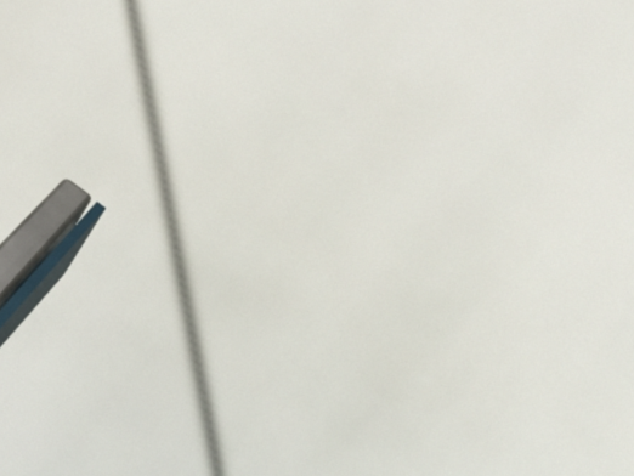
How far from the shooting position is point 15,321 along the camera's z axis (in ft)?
1.779

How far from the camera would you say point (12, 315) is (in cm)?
53.1

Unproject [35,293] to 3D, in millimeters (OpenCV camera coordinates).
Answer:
(-48, 9, 542)

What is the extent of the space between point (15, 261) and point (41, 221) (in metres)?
0.011

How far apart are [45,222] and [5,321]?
0.080 feet

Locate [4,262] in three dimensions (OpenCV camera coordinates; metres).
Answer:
(-0.053, 0.004, 0.536)

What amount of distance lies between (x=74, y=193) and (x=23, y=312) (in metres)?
0.023

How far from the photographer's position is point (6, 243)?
538 millimetres

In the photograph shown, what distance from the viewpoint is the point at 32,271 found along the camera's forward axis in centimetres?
54.4

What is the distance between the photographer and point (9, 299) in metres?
0.541

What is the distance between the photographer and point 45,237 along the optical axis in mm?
543

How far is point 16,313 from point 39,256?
11 mm

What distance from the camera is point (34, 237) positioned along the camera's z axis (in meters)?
0.542

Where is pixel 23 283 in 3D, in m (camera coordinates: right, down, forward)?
(-0.050, 0.008, 0.545)

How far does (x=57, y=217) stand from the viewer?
1.794 feet

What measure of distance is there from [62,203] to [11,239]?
14 mm

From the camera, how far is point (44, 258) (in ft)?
1.796
